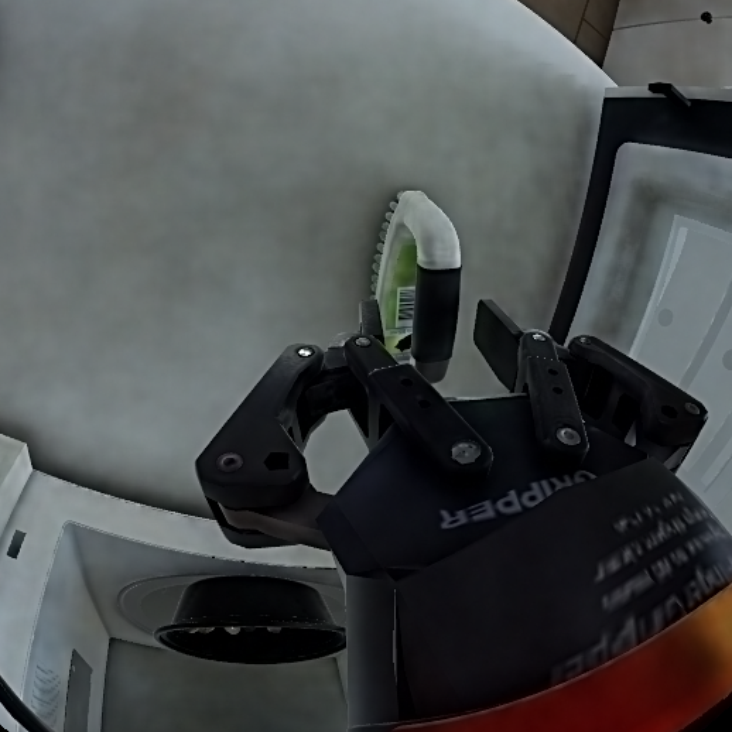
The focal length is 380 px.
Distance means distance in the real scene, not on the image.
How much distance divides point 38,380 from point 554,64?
42.1 centimetres

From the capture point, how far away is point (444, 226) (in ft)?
0.50

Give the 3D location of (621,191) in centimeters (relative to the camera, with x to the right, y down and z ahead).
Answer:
(15.8, -9.9, 17.5)

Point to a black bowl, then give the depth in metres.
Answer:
[218,597], 0.251 metres

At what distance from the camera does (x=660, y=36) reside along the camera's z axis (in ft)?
1.64

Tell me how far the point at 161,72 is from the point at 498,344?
0.21 meters

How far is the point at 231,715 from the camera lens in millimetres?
347

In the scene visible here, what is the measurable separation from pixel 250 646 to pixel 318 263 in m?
0.40

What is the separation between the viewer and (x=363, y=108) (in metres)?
0.17

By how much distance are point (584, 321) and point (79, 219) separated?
0.32m

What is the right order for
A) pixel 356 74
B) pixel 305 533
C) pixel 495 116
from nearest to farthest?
pixel 305 533 < pixel 356 74 < pixel 495 116

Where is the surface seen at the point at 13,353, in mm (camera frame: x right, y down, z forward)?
(-252, 4, 188)

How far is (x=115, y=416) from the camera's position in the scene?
0.23m

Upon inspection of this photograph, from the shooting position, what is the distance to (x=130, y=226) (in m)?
0.17

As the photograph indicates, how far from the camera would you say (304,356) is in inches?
4.40

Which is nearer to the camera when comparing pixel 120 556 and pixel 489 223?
pixel 489 223

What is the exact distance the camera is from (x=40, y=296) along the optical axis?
0.17m
